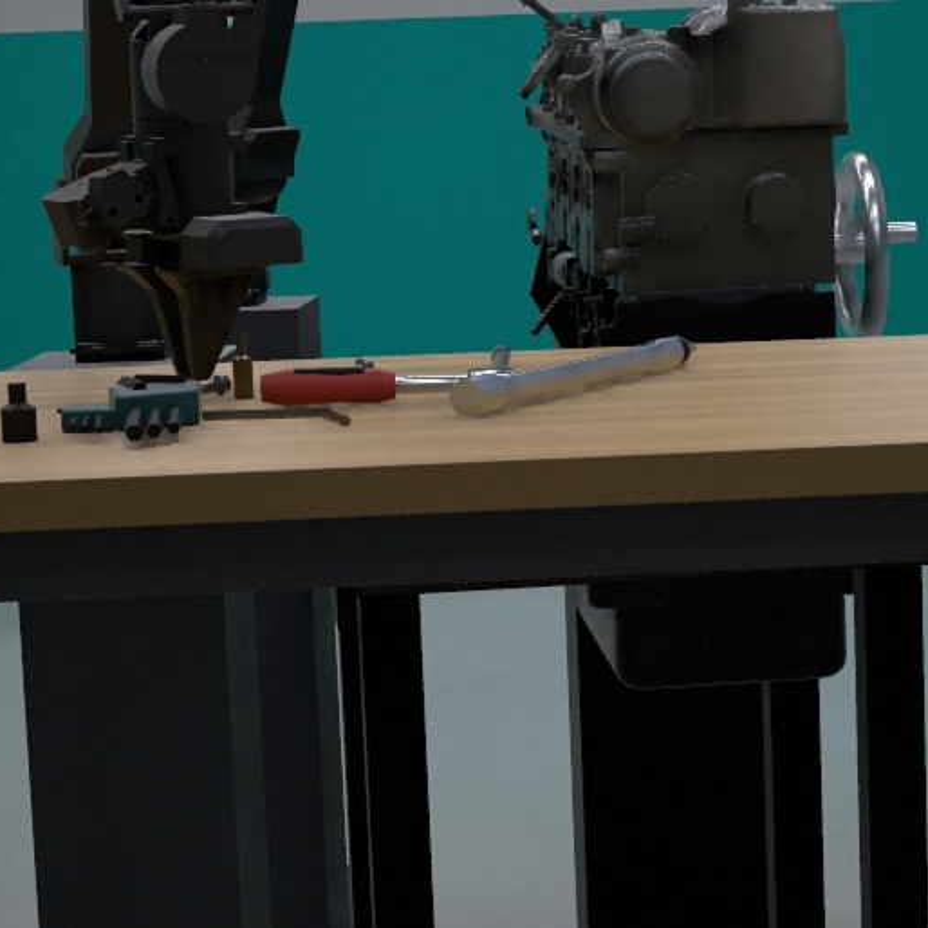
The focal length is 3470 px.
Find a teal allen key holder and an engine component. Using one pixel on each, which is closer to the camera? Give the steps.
Teal allen key holder: at (157, 396), depth ≈ 192.2 cm
Engine component: at (770, 83), depth ≈ 241.4 cm
Compare the depths: 192.2 < 241.4
Closer to the camera: teal allen key holder
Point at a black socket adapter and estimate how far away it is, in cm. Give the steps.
Location: (13, 414)
Edge pixels: (18, 382), (18, 443)
Size in the image = 443 − 382 = 61 px
Actual size ≈ 3.3 cm
Depth = focal length × actual size ÷ size in the image = 3470 × 3.3 ÷ 61 = 187.7 cm
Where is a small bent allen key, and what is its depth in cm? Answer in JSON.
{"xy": [340, 417], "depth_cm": 190.8}
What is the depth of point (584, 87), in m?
2.401
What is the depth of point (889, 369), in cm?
210.6
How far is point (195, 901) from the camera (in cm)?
237.9
